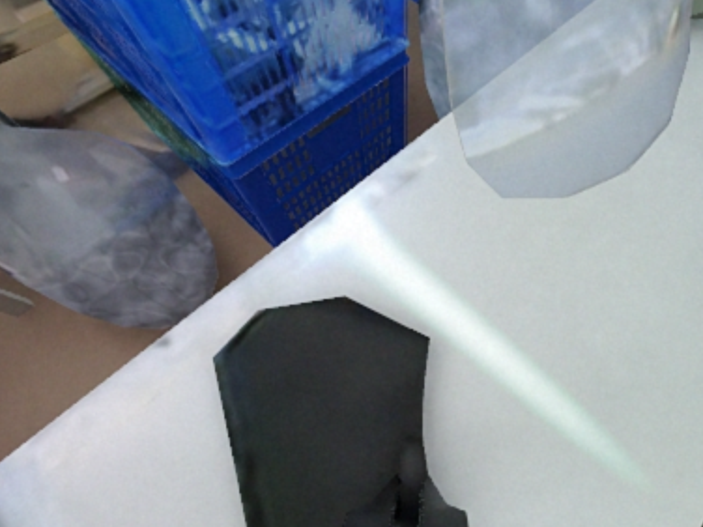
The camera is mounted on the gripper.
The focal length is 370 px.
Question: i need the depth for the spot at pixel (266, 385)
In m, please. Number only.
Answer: 0.160

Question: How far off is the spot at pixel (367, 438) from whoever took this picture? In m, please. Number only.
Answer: 0.143

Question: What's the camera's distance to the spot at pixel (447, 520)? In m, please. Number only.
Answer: 0.093

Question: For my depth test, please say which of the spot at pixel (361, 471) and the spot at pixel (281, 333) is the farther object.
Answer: spot at pixel (281, 333)

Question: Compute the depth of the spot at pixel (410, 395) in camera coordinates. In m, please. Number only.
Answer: 0.147

